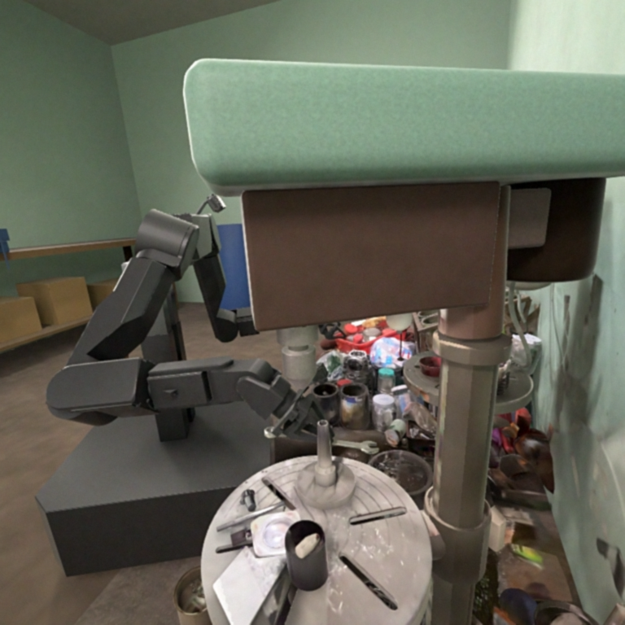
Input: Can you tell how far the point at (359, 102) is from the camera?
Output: approximately 29.7 cm
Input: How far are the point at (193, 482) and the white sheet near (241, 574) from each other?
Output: approximately 50.6 cm
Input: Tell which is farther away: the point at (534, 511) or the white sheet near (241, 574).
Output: the point at (534, 511)
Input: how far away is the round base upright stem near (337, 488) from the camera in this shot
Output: approximately 57.3 cm
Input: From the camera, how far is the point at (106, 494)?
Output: approximately 87.3 cm
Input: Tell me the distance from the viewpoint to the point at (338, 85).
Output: approximately 29.0 cm
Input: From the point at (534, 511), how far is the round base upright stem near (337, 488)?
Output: approximately 85.7 cm
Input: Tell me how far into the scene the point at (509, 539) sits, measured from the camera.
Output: approximately 96.7 cm
